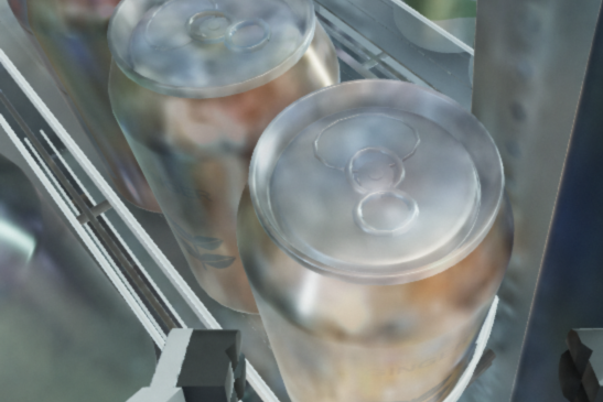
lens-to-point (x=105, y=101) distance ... 19.9 centimeters
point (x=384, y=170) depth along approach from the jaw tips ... 1.8 centimeters
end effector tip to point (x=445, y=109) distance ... 5.5 centimeters
